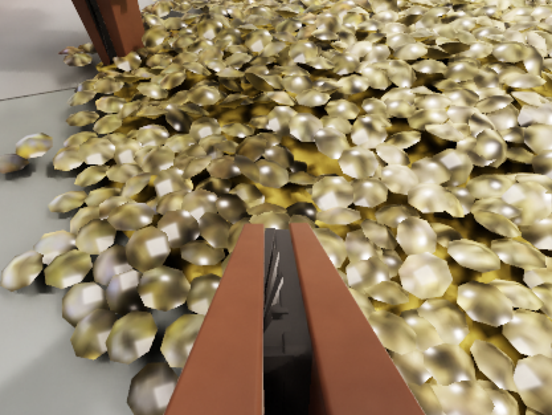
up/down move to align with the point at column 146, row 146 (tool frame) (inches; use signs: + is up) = 1
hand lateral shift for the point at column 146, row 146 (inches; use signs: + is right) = -2
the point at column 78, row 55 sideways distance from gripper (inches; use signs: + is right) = -4
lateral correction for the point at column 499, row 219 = right
